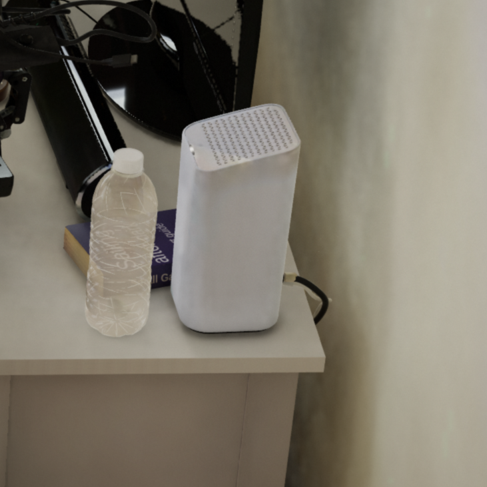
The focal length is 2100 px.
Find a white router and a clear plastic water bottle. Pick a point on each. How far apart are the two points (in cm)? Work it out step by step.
White router: pixel (246, 151), depth ≈ 203.2 cm
Clear plastic water bottle: pixel (111, 297), depth ≈ 204.7 cm
Difference across the image ≈ 19.4 cm
Depth difference = 204.7 − 203.2 = 1.5 cm
Total distance = √(difference across the image² + depth difference²) = √(19.4² + 1.5²) = 19.5 cm
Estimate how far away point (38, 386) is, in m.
2.069
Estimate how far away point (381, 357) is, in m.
2.060
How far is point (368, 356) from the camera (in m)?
2.123
